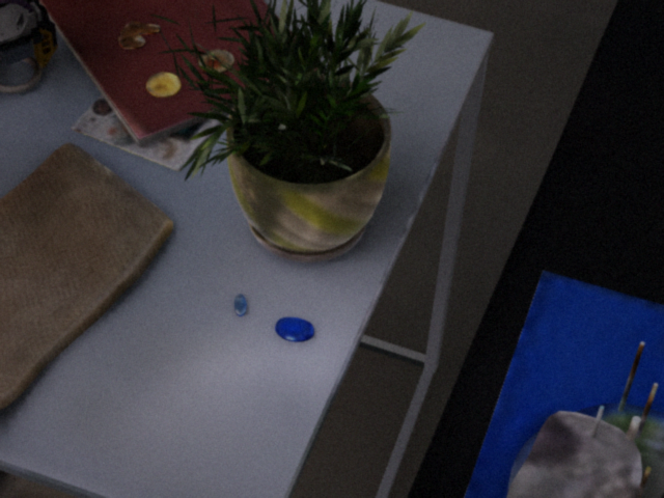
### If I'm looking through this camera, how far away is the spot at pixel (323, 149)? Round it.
149 centimetres

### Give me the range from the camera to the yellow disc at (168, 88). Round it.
172 centimetres

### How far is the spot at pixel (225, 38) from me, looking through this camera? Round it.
144 centimetres

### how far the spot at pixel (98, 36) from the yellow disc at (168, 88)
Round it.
14 centimetres

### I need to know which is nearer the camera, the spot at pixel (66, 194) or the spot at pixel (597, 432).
The spot at pixel (597, 432)

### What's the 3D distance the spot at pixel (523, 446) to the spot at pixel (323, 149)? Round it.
38 centimetres

